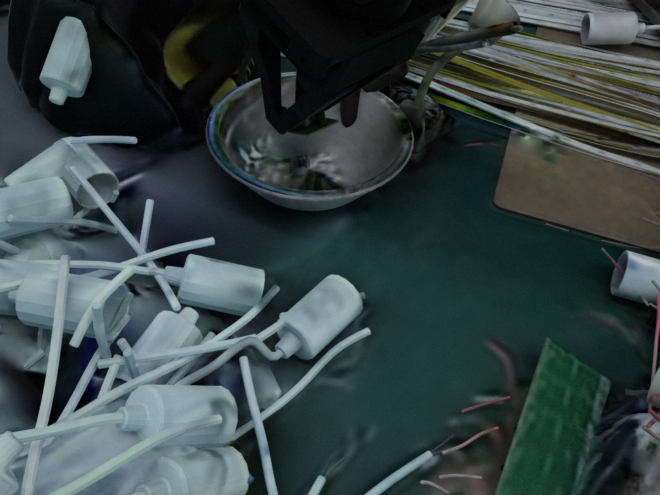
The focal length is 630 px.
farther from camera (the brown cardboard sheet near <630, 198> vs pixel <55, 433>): brown cardboard sheet near <630, 198>
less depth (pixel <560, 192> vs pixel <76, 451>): pixel <76, 451>
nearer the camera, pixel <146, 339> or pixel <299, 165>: pixel <146, 339>
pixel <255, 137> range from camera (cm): 43.7
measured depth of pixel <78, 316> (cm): 27.2
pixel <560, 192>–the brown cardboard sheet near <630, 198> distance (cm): 4.8
